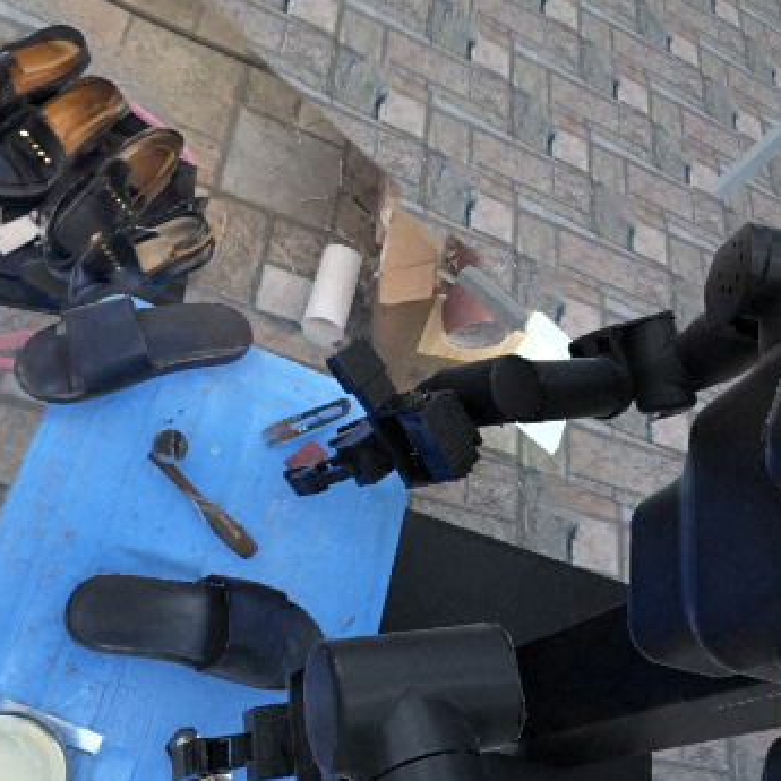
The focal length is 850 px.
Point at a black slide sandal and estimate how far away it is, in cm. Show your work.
Pixel: (96, 352)
Edges: (13, 371), (241, 312)
Apparent size = √((241 - 13)² + (371 - 312)²) = 236 px
Real size ≈ 28.1 cm
Distance = focal length × real size / apparent size = 850 × 28.1 / 236 = 101.2 cm
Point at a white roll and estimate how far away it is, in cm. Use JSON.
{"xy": [342, 281], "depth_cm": 181.6}
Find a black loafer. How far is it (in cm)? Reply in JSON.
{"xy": [12, 150], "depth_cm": 123.9}
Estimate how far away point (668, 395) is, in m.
1.045
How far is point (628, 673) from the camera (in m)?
1.054
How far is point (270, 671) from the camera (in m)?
0.922
